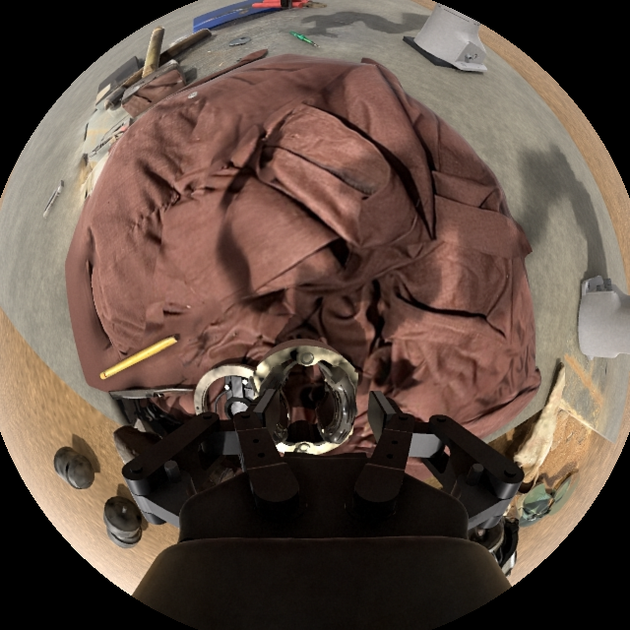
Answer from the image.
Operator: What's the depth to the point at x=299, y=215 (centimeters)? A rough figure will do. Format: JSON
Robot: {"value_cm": 20}
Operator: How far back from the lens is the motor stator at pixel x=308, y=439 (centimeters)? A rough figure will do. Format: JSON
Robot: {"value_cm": 17}
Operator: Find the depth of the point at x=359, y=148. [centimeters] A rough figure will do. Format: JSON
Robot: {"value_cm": 20}
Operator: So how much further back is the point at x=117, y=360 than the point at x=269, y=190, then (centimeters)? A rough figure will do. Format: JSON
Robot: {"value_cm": 3}
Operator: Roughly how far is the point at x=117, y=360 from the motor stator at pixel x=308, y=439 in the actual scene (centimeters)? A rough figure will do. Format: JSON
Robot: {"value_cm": 28}
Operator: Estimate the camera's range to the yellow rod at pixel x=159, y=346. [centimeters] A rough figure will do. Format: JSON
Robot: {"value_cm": 22}
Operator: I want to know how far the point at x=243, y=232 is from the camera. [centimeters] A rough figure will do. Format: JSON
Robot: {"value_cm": 20}
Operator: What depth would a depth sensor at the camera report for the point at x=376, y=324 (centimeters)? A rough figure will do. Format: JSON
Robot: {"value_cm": 22}
